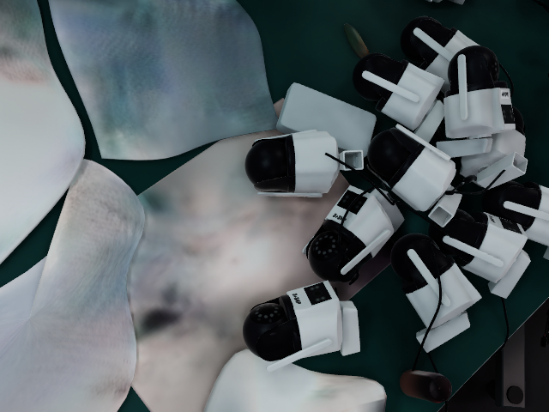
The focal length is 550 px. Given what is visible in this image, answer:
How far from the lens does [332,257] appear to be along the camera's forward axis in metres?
0.980

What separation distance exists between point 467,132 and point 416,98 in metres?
0.116

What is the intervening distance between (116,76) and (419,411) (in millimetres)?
864

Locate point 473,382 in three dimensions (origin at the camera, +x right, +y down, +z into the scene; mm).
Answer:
(690, 610, 1910)

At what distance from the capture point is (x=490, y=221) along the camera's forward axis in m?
1.058

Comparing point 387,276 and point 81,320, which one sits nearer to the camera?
point 81,320

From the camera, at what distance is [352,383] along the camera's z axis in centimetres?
99.7

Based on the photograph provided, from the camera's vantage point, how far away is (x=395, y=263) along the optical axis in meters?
1.042

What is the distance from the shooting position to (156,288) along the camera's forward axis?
994 millimetres

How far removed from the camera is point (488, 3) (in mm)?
1306

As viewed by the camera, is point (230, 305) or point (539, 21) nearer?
point (230, 305)

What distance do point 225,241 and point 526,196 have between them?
0.601m

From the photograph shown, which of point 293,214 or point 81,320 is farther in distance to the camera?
point 293,214

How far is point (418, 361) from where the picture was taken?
1079 mm

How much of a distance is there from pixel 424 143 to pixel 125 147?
56.5cm

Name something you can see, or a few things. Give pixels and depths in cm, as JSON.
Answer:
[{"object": "dark rounded cylinder", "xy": [431, 390], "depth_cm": 95.7}]

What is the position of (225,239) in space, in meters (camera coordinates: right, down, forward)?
(-0.093, 0.062, 1.042)

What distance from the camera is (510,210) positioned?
1.096 m
